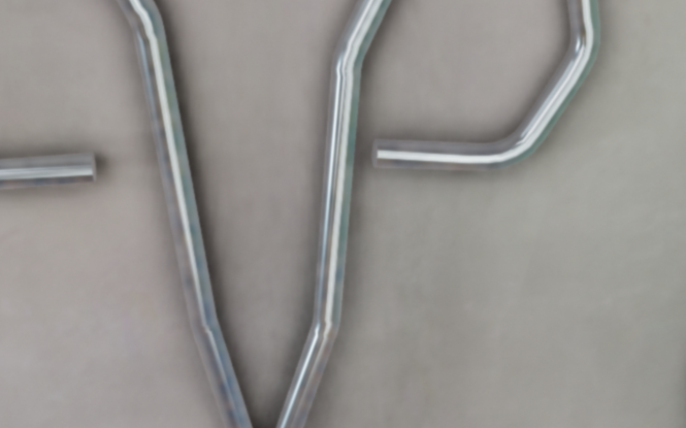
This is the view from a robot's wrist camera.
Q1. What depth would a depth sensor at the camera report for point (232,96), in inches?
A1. 5.7 inches

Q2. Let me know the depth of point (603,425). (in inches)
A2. 7.4 inches

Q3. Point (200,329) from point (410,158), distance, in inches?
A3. 1.9 inches

